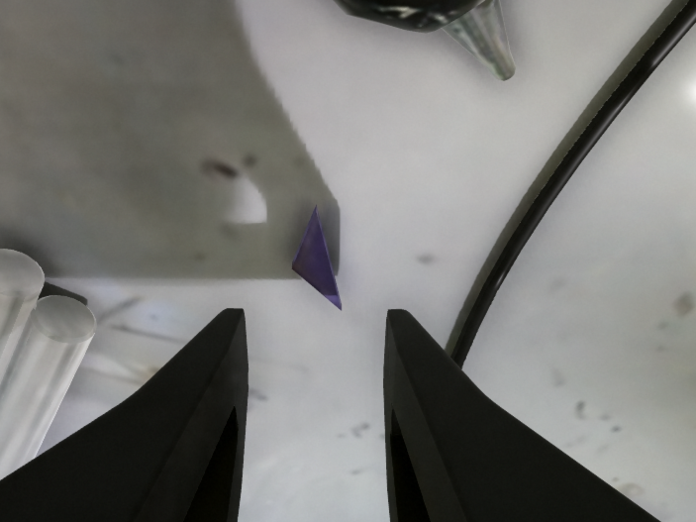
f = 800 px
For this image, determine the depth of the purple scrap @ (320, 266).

about 12.9 cm

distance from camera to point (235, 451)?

about 10.6 cm

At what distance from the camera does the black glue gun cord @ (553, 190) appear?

about 12.1 cm

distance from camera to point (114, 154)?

about 12.0 cm

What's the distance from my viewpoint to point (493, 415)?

about 7.8 cm

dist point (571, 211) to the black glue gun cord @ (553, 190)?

about 0.8 cm

